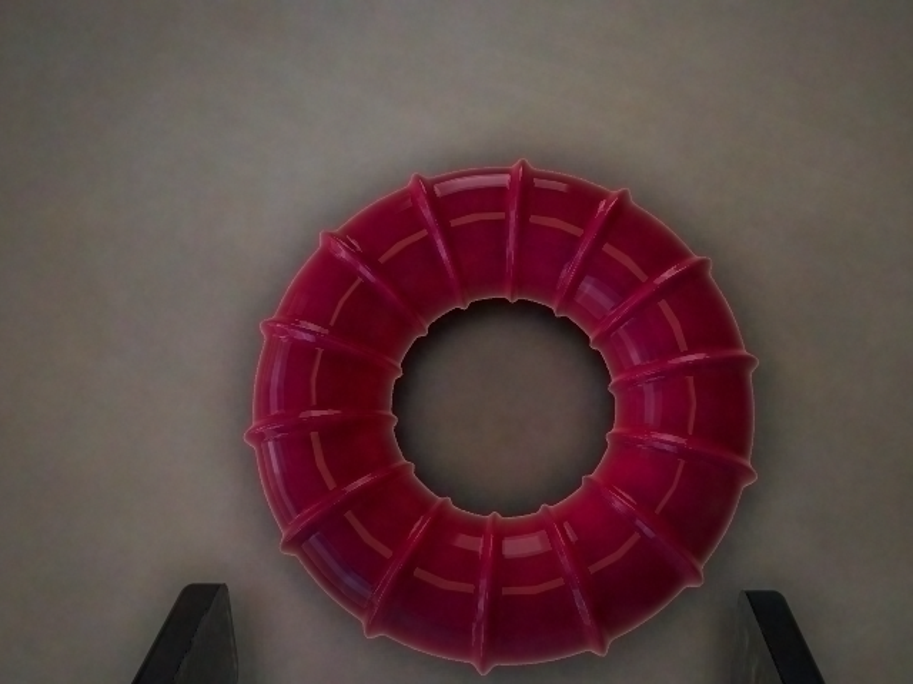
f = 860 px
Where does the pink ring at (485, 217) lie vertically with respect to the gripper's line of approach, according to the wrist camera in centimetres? up by 6.6
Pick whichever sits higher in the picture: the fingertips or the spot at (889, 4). The spot at (889, 4)
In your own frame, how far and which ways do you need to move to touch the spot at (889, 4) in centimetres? right by 9.1, up by 10.2 and forward by 7.7
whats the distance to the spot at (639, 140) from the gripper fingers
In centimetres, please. 10.1
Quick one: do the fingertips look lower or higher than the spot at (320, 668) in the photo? Higher
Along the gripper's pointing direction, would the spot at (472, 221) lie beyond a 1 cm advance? Yes
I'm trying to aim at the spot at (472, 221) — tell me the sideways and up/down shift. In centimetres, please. left by 0.2 and up by 6.5
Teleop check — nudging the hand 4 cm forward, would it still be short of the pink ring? No
